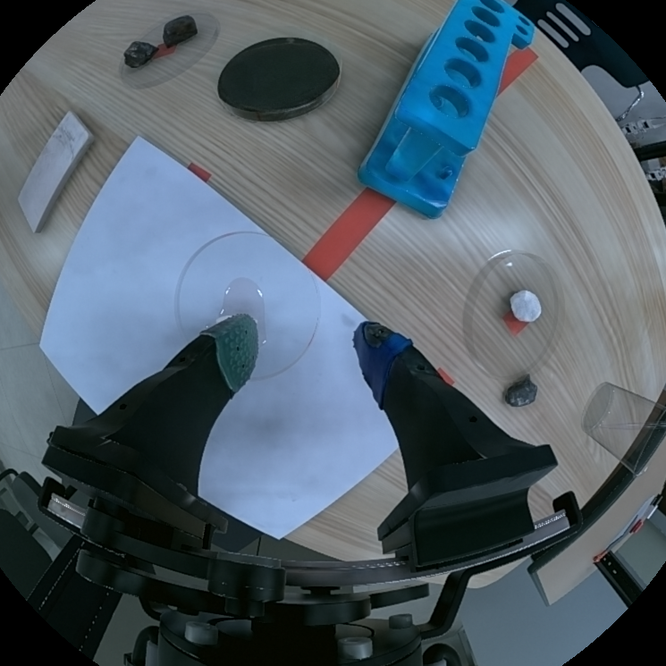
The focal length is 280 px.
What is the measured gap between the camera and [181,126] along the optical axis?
0.137m

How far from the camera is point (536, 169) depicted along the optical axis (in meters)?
0.154

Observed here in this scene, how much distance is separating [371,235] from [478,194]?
3.36 inches

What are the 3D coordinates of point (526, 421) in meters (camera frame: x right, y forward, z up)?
(0.175, 0.203, -0.080)

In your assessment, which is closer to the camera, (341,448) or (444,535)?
(444,535)

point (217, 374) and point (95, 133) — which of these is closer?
point (217, 374)

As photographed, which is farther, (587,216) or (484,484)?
(587,216)

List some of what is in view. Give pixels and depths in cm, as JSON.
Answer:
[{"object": "clear beaker", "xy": [604, 421], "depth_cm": 17.4}, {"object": "blue test tube rack", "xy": [452, 97], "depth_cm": 8.3}, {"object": "clear petri dish", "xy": [502, 360], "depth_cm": 18.3}, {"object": "dark grey mineral", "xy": [521, 390], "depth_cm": 18.1}]

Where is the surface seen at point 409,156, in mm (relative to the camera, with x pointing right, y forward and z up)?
(37, 113, 85)

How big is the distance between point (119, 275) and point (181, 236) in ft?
0.191

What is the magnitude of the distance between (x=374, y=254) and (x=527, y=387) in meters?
0.156

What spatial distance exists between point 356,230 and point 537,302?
13.8 cm

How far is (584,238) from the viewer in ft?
0.551

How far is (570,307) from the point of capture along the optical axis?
0.596 feet

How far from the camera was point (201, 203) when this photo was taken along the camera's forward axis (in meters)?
0.149

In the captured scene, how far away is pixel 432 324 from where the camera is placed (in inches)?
6.99

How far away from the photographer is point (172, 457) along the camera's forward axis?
0.067m

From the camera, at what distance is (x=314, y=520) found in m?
0.214
